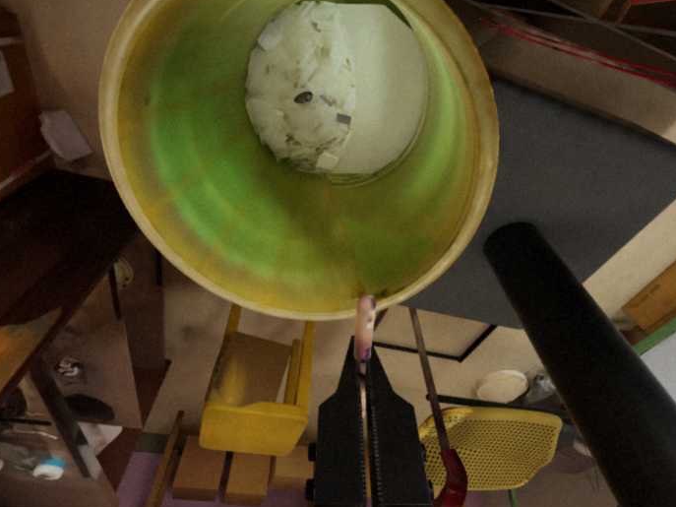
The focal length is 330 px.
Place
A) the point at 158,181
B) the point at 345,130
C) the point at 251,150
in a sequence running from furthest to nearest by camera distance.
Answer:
the point at 345,130 > the point at 251,150 > the point at 158,181

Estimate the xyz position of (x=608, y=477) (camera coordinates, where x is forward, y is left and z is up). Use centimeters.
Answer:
(43.7, -36.0, -29.9)

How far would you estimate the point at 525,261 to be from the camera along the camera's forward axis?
2.210ft

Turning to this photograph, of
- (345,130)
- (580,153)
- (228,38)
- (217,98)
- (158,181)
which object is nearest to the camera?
(158,181)

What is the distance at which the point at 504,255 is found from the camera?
72.1 cm

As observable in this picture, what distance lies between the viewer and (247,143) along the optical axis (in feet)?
1.444

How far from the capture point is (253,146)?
453 mm

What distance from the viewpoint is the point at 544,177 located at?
27.16 inches

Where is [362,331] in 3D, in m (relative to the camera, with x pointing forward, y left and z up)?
(0.107, -0.008, -0.025)

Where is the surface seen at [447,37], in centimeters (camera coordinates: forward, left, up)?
(18.6, -6.0, 11.8)

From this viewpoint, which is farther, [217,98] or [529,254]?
[529,254]

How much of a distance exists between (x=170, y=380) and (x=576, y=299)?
173.0cm

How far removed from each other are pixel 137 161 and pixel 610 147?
0.798 m

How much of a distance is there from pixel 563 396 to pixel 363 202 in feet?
1.451

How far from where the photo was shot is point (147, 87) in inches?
9.30

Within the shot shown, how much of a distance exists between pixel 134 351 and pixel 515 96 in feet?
5.139

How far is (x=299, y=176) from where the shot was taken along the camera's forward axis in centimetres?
51.9

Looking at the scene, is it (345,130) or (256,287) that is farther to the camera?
(345,130)

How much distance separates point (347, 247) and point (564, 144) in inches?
20.77

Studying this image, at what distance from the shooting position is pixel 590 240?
79.8cm

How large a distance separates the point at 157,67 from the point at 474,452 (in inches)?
44.56

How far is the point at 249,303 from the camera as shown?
1.055ft

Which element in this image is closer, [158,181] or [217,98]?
[158,181]
